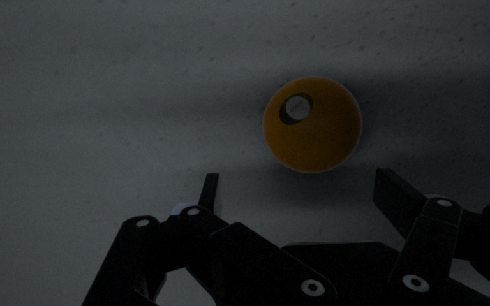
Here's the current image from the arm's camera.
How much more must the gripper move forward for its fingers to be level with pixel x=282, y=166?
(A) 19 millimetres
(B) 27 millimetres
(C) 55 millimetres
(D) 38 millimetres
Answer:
C
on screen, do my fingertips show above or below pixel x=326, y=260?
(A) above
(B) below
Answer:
A
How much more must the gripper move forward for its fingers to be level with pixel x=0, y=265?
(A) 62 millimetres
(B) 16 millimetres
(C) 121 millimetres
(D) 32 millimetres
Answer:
A
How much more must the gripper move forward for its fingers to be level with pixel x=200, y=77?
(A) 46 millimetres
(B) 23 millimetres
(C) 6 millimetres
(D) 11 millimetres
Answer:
A
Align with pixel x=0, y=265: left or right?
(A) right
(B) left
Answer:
B
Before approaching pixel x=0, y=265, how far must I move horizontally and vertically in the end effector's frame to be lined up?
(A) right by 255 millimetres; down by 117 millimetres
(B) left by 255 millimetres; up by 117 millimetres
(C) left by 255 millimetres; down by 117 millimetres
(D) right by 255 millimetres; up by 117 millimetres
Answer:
C
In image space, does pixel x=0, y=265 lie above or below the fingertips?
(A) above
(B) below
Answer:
B
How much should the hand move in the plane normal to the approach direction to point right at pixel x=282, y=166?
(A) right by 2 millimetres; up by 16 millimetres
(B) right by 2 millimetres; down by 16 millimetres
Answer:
B
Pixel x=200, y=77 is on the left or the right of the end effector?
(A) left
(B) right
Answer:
A
